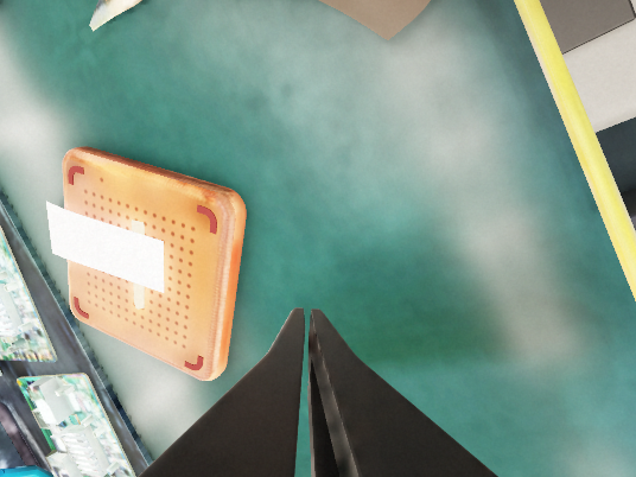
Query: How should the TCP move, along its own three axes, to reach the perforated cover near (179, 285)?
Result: Left 7.3 centimetres / down 4.6 centimetres / forward 8.7 centimetres.
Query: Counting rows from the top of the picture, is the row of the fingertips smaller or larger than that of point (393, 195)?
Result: Larger.
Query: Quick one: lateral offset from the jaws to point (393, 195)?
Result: Right 4.1 centimetres.
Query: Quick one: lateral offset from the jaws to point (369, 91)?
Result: Right 2.8 centimetres.
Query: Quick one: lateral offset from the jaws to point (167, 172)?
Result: Left 7.6 centimetres.
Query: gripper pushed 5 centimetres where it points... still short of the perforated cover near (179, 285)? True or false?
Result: True.
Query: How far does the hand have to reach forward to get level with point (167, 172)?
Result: 10.6 centimetres.
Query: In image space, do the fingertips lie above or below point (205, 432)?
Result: Above.
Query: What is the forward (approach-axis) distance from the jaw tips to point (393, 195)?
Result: 6.5 centimetres.
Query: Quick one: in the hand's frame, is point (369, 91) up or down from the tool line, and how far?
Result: Up 6.2 centimetres.
